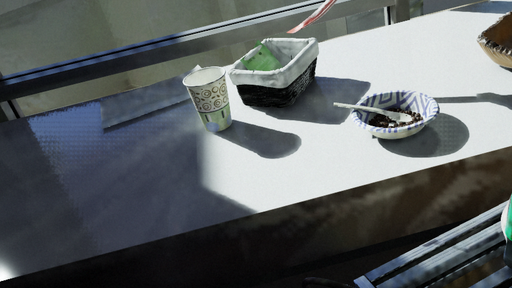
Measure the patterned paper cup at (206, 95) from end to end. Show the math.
Physical span ≈ 13.4 cm
Edges: (203, 68), (211, 132)
Apparent span = √((211 - 203)² + (132 - 68)²) = 64 px
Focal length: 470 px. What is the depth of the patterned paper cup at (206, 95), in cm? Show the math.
Distance from the camera = focal length × physical span / apparent span = 470 × 13.4 / 64 = 98.4 cm
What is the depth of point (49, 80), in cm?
134.3
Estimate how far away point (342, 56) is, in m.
1.178
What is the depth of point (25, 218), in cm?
84.0
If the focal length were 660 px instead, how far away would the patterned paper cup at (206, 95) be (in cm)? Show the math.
Distance from the camera = focal length × physical span / apparent span = 660 × 13.4 / 64 = 138.2 cm
